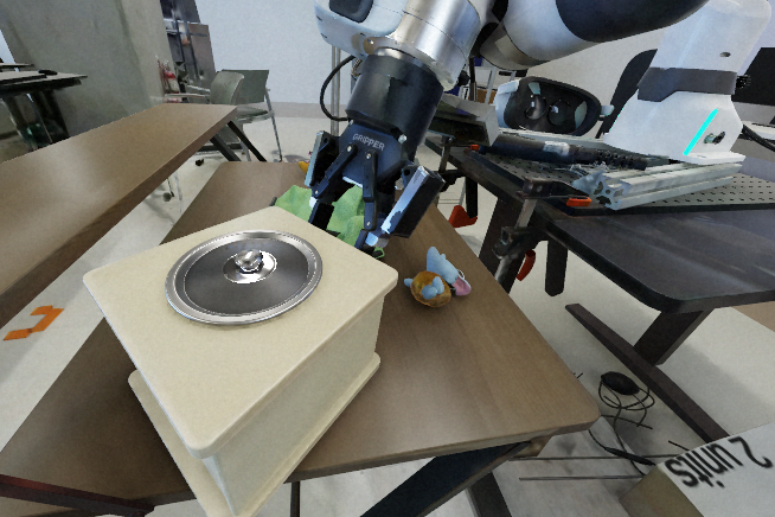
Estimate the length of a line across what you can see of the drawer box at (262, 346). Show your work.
Real span: about 21.0 cm
Edge pixels: (147, 414), (393, 269)
Apparent span = sqrt((393 - 147)^2 + (414 - 269)^2) = 286 px
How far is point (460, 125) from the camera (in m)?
0.285
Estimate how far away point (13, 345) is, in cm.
98.9
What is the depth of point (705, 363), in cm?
113.0
